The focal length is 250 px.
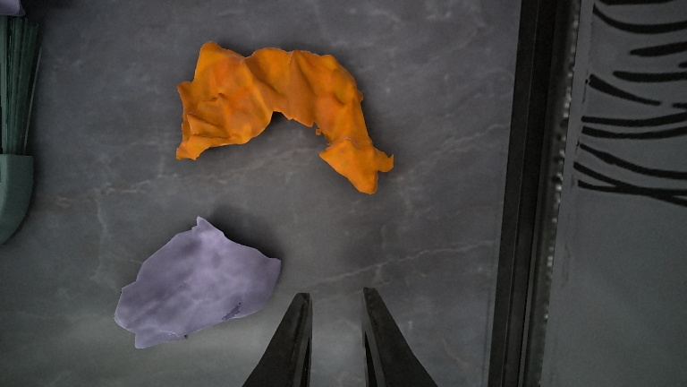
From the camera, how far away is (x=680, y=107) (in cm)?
10.6

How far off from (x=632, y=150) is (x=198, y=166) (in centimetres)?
21.0

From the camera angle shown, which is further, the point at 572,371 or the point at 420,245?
the point at 572,371

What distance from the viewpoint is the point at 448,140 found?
120 millimetres

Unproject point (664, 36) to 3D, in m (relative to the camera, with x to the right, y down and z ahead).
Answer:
(0.144, -0.070, 0.113)

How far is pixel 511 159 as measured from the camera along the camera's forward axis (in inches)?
6.10

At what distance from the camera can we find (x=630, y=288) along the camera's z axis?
0.394ft

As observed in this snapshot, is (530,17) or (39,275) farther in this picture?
(530,17)

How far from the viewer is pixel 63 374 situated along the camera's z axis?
127 millimetres

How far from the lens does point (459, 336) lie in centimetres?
12.6

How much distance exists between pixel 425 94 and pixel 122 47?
0.468ft

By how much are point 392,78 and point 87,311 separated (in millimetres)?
187

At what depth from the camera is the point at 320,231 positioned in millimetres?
123

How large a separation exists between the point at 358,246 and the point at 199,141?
0.084 metres

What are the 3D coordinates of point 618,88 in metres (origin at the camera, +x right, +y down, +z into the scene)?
(0.142, -0.054, 0.130)

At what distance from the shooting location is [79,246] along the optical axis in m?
0.123

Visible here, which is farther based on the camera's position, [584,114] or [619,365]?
[584,114]

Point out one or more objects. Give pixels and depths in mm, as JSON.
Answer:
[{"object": "orange paper scrap", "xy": [241, 96], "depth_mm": 104}, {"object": "purple paper scrap", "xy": [203, 298], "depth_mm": 107}]
